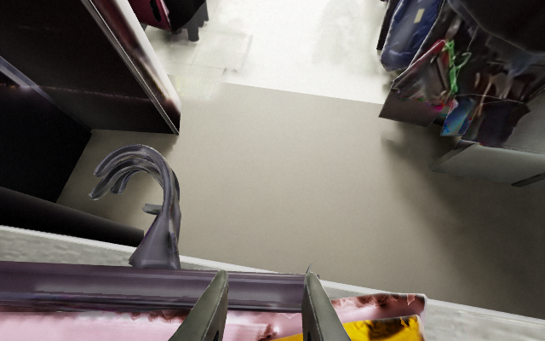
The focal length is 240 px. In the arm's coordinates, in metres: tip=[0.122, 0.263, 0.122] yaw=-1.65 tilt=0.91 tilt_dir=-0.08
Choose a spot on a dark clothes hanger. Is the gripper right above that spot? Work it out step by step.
Dark clothes hanger: pixel (174, 290)
Going straight down, the gripper lands at: (267, 275)
Gap right in the image ~ -0.062 m
Gap up in the image ~ -0.013 m
Image right, in the arm's axes = (cos(yaw), sin(yaw)) = (cos(-1.65), sin(-1.65)) = (-0.079, -0.997)
Image up, in the arm's axes = (-sin(yaw), cos(yaw)) = (0.997, -0.079)
Move = gap right * image right + gap up * image up = -0.062 * (-0.079, -0.997) + (-0.013) * (0.997, -0.079) = (-0.008, 0.063) m
Target = tip + move = (0.122, 0.263) + (-0.008, 0.063) = (0.114, 0.326) m
Length of the move = sqrt((-0.008)**2 + 0.063**2) = 0.064 m
Lined up (within 0.02 m)? 0.064 >= 0.02, so no
